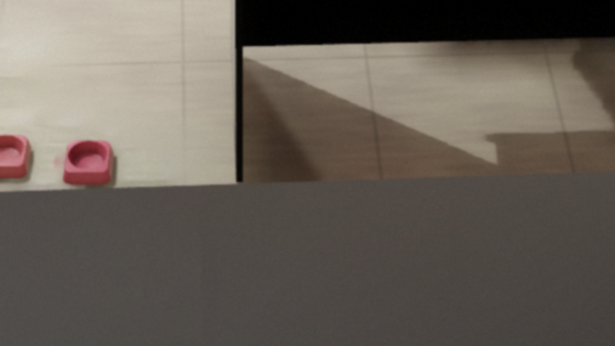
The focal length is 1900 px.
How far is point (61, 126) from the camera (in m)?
4.566
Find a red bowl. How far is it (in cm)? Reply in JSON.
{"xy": [98, 162], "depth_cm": 447.2}
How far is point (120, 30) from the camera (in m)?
4.852
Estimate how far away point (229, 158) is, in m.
4.509
